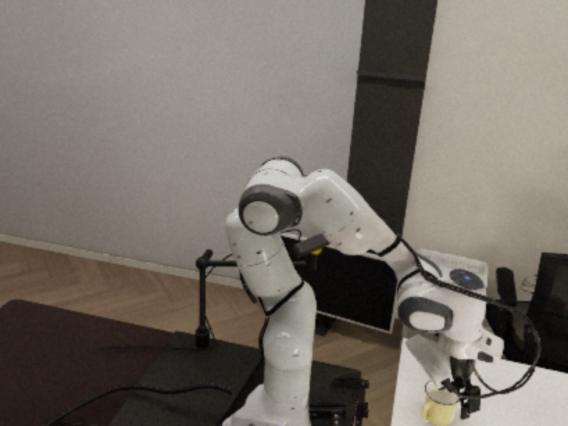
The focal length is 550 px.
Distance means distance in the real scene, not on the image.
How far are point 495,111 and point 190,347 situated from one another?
176.3 cm

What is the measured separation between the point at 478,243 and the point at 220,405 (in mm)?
1815

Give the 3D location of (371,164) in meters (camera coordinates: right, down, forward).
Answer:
(0.451, -0.251, 2.815)

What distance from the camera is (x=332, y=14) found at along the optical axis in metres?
2.55

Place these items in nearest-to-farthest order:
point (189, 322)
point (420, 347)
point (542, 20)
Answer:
point (420, 347), point (542, 20), point (189, 322)

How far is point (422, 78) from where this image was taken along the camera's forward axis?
251.5 cm

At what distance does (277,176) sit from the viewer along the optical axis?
1.08 metres

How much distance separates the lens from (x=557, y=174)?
2.60m

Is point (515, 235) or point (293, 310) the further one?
point (515, 235)

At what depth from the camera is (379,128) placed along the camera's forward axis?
2722mm

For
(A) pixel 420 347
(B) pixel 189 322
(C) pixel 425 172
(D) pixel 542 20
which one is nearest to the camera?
(A) pixel 420 347

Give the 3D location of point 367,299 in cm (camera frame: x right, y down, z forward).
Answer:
(42.1, 43.0, 280.2)

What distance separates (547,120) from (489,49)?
43.0cm

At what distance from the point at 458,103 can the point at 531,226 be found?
0.73 m

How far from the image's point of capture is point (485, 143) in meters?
2.63

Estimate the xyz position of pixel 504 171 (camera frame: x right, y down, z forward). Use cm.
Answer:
(107.8, -20.4, 266.3)

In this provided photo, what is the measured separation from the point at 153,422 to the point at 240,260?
0.59 m

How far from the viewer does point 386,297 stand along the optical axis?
108.40 inches

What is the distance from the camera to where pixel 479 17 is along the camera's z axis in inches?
94.45

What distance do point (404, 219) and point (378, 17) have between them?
3.441ft

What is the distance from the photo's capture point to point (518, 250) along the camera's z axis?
2.82 metres

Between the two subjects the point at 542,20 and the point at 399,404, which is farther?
the point at 542,20

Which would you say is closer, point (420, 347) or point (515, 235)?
point (420, 347)
